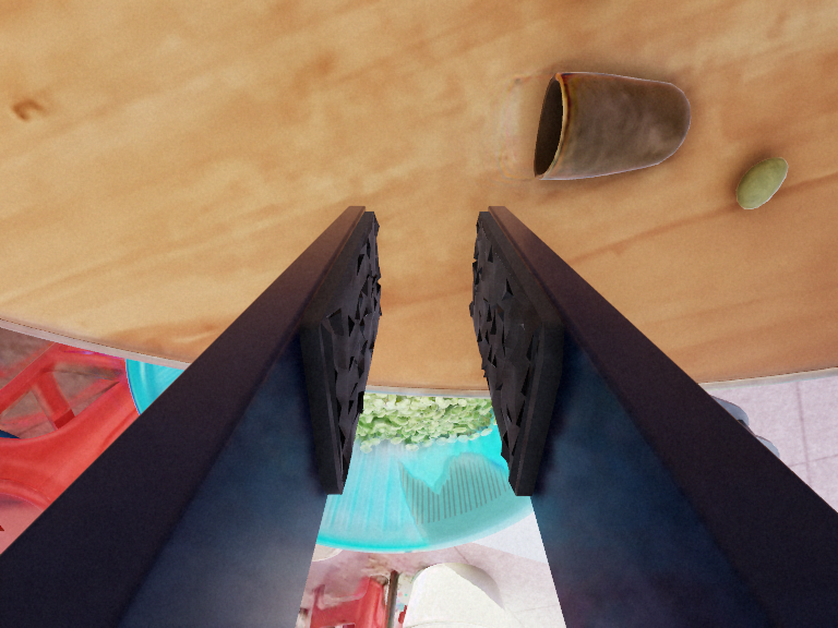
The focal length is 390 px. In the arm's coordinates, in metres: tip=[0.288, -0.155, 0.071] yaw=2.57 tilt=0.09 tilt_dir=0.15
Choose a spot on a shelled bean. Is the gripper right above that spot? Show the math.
Shelled bean: at (752, 183)
Where the gripper would land: (433, 214)
Gap right in the image ≈ 0.086 m
Gap up in the image ≈ 0.012 m
Image right, in the arm's axes = (cos(yaw), sin(yaw)) = (cos(2.57), sin(2.57)) = (-0.841, 0.541)
Image up, in the arm's axes = (-sin(yaw), cos(yaw)) = (-0.541, -0.841)
Move = gap right · image right + gap up · image up = 0.086 · (-0.841, 0.541) + 0.012 · (-0.541, -0.841) = (-0.079, 0.036) m
New position = tip + move = (0.288, -0.155) + (-0.079, 0.036) = (0.209, -0.119) m
Length of the move = √((-0.079)² + 0.036²) = 0.087 m
Lined up (within 0.02 m)? 0.087 ≥ 0.02, so no
